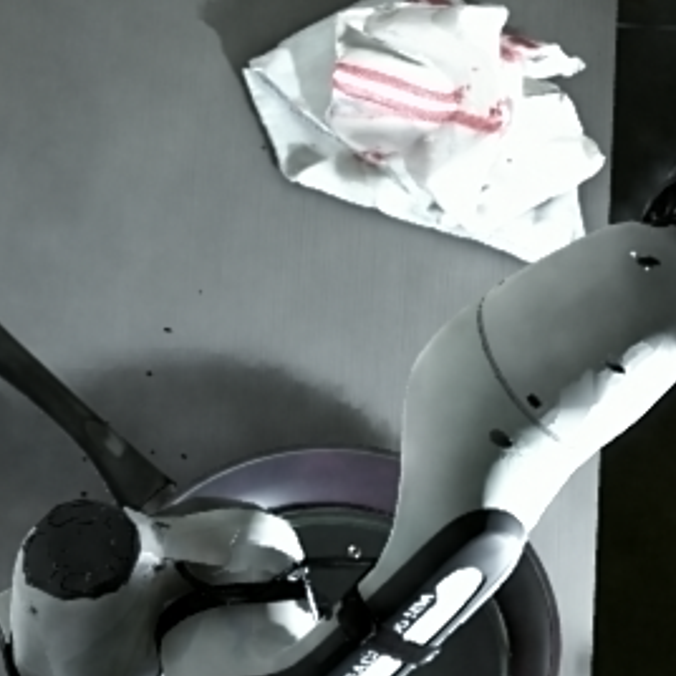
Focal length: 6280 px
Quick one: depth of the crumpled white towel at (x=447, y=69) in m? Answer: roughly 4.47 m
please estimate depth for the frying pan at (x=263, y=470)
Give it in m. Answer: roughly 4.31 m
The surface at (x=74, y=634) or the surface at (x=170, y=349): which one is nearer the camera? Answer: the surface at (x=74, y=634)
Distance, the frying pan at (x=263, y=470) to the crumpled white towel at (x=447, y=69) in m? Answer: roughly 0.35 m
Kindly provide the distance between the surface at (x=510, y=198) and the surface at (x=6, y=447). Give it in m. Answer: roughly 0.40 m
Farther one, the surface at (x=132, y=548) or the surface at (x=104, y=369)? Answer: the surface at (x=104, y=369)
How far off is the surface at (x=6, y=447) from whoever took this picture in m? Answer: roughly 4.37 m
